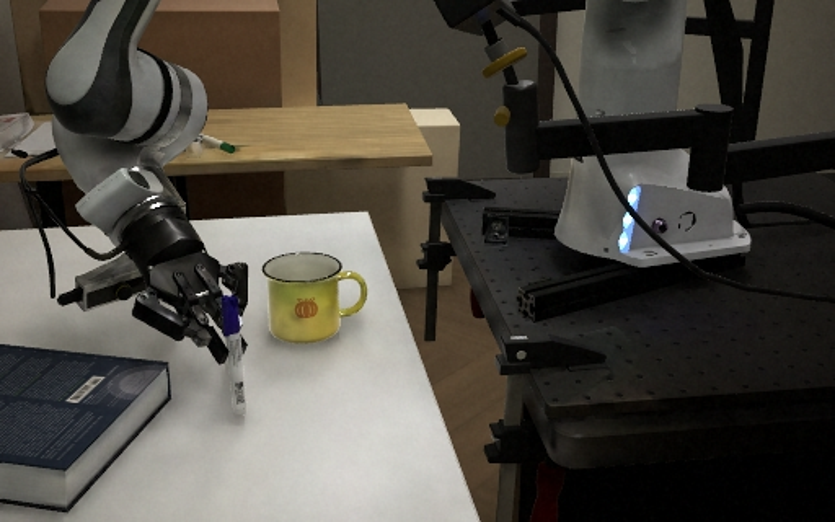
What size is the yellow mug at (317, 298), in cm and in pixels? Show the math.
True span: about 12.3 cm
Opposite edges: (267, 298), (366, 298)
Span in pixels = 366 - 267 = 99 px
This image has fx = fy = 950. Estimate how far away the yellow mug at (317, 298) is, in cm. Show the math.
Distance from the camera = focal length * true span / span in pixels = 950 * 12.3 / 99 = 118.0 cm
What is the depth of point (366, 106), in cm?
263.5
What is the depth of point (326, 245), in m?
1.475
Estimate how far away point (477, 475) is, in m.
2.143
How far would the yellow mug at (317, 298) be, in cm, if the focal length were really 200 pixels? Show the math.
Distance from the camera = focal length * true span / span in pixels = 200 * 12.3 / 99 = 24.8 cm
